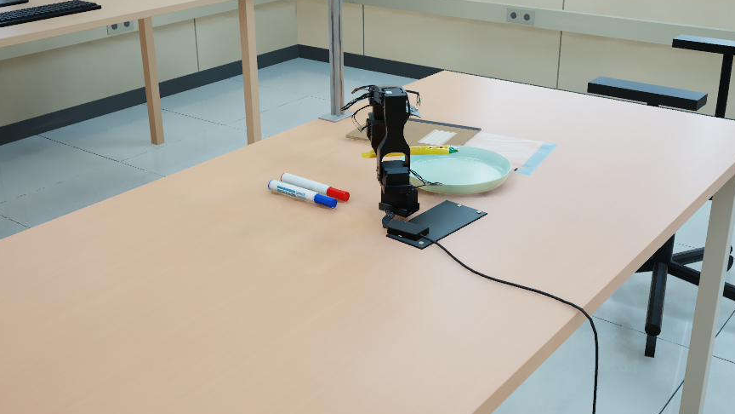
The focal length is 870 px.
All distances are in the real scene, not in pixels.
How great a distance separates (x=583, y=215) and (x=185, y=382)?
650 millimetres

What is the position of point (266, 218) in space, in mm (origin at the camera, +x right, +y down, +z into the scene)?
(-148, 17, 1273)

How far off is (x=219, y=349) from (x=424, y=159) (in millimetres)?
631

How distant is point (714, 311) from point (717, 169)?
17.14 inches

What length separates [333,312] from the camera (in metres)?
1.02

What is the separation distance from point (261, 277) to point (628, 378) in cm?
134.5

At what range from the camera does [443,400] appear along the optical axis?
34.03 inches

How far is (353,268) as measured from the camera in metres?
1.12

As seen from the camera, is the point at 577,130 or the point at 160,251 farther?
the point at 577,130

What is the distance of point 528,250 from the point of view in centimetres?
116.8

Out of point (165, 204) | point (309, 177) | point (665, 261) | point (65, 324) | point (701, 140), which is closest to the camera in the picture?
point (65, 324)

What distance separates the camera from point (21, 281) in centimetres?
110.1

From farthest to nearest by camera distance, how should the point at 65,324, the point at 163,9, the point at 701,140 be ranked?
the point at 163,9 > the point at 701,140 > the point at 65,324

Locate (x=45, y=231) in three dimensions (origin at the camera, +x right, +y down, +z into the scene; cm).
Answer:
(-46.1, 3.5, 123.9)

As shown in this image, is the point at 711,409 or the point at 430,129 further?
the point at 711,409

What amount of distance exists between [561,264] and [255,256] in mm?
404

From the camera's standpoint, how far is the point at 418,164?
1.46 meters

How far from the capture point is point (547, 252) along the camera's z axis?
116.3cm

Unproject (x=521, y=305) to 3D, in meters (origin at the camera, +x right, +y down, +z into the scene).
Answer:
(0.183, 0.117, 1.035)

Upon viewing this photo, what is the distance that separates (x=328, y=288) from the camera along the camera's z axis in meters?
1.08

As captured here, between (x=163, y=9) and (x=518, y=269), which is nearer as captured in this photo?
(x=518, y=269)

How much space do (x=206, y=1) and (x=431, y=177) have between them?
1833mm

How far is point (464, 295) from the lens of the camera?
41.69 inches
